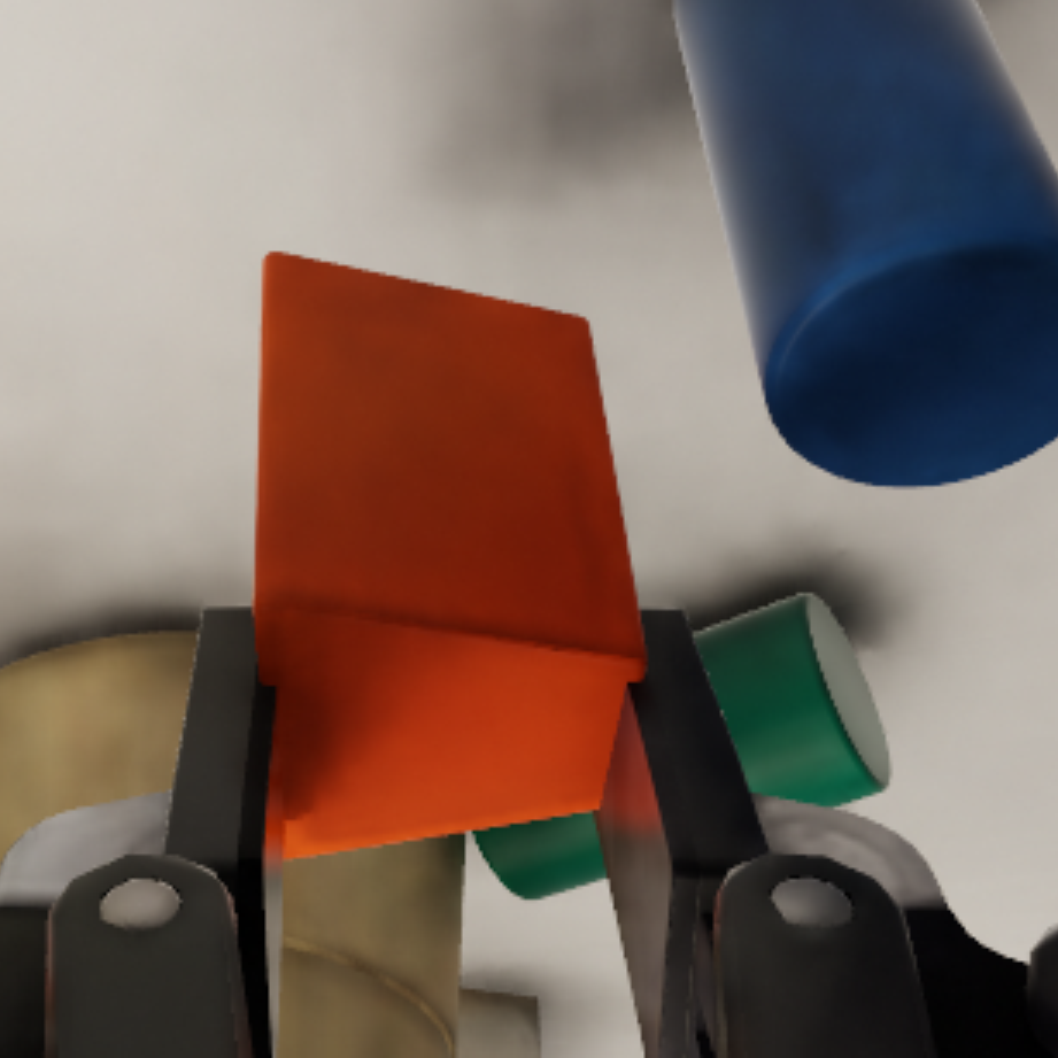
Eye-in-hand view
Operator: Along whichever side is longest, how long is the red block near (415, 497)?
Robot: 5 cm
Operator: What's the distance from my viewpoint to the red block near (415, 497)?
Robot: 14 cm
